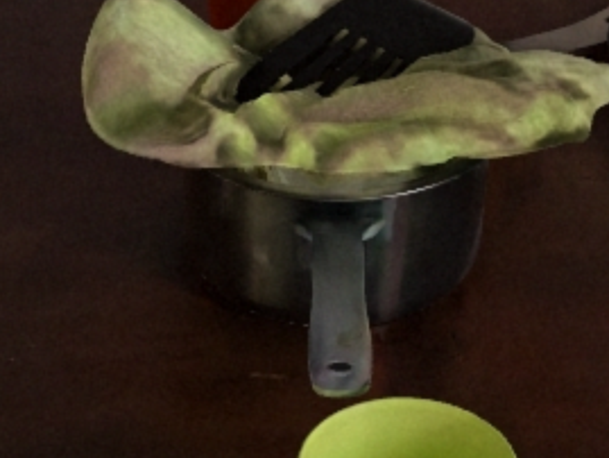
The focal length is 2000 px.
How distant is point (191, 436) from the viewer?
82.5 centimetres

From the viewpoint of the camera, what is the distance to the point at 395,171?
33.54 inches

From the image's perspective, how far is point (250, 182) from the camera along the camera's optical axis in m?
0.839

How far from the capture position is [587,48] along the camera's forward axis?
106.6 centimetres

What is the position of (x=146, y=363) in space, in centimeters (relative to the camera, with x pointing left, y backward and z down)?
(6.9, -86.5, 5.8)

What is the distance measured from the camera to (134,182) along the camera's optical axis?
0.985 metres

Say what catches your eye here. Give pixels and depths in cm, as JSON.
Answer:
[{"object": "black slotted spatula", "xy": [408, 19], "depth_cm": 91.8}, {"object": "light green cloth", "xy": [453, 112], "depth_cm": 83.8}, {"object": "steel pot", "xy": [277, 250], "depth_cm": 86.0}]

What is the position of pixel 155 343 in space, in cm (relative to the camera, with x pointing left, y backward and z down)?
(6.6, -87.7, 5.0)

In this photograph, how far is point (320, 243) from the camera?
2.683 ft

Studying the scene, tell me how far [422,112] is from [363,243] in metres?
0.061

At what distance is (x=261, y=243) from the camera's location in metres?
0.862

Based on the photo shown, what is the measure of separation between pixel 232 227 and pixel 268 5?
0.122 meters

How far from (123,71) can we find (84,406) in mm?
145

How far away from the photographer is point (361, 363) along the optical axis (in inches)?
28.05

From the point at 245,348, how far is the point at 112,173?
0.516 ft
